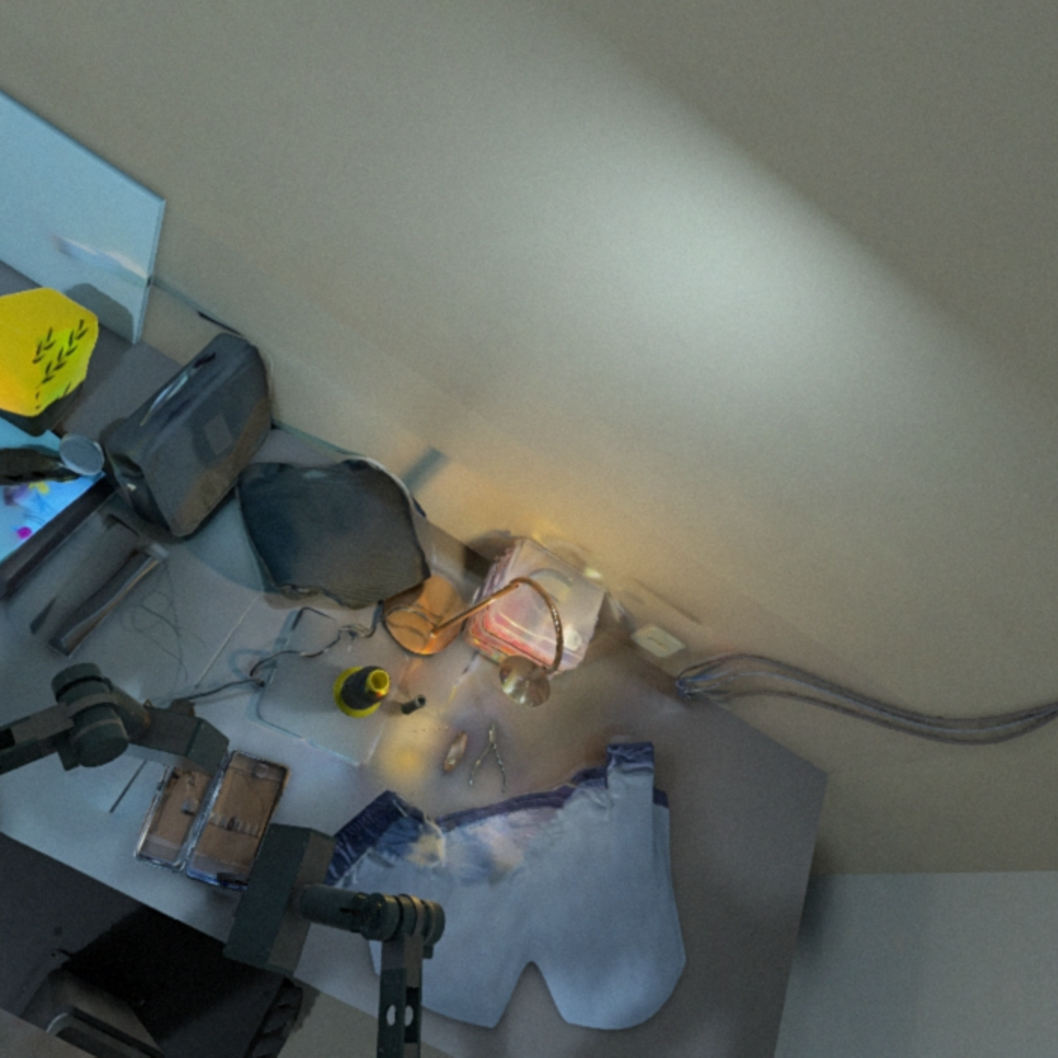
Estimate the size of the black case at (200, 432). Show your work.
True size ≈ 27.6 cm
Edges: (130, 503), (271, 362)
Size in the image = √((271 - 130)² + (503 - 362)²) = 199 px
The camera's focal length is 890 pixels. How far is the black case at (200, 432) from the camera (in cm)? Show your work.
Depth = focal length × true size / size in the image = 890 × 27.6 / 199 = 123.4 cm
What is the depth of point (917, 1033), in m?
1.651
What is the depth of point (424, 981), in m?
1.195
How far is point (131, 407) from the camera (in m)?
1.319
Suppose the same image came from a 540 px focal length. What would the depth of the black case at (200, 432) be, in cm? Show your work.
Depth = focal length × true size / size in the image = 540 × 27.6 / 199 = 74.9 cm
